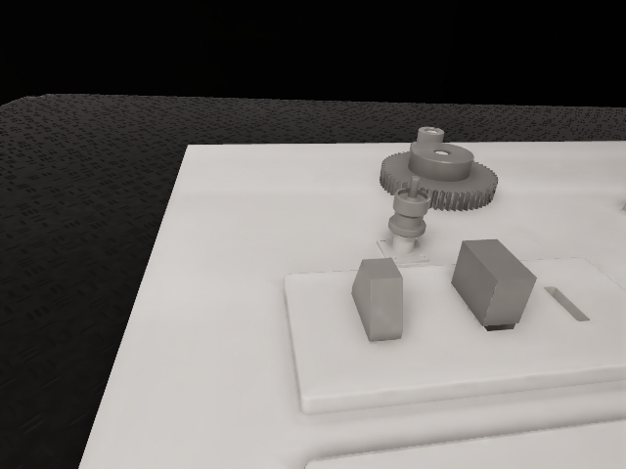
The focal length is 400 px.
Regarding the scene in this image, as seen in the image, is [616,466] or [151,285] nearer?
[616,466]

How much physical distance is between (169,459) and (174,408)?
0.043ft

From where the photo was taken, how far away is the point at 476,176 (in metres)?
0.218

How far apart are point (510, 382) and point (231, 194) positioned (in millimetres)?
151

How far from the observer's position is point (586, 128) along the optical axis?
1.241 ft

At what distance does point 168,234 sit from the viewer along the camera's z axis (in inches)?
6.80

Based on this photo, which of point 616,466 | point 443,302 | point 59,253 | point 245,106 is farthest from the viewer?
point 245,106

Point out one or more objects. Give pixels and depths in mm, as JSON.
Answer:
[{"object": "large grey gear", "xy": [459, 189], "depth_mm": 202}, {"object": "stepped grey cylinder", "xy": [409, 204], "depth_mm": 149}, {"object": "small grey block", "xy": [509, 292], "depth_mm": 114}]

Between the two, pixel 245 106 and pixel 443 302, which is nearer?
pixel 443 302

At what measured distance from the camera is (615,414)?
0.345 feet

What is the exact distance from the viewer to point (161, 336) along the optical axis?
12.2cm

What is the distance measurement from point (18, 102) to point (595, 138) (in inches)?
20.32

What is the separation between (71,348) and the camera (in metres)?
0.123

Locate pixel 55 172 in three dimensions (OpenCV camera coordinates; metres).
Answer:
(-0.150, -0.036, 0.236)

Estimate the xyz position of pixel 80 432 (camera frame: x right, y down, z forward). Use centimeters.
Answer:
(-5.8, 4.9, 10.1)

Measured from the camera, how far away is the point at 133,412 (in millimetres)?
100

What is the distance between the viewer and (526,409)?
105mm

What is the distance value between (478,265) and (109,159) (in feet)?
0.760
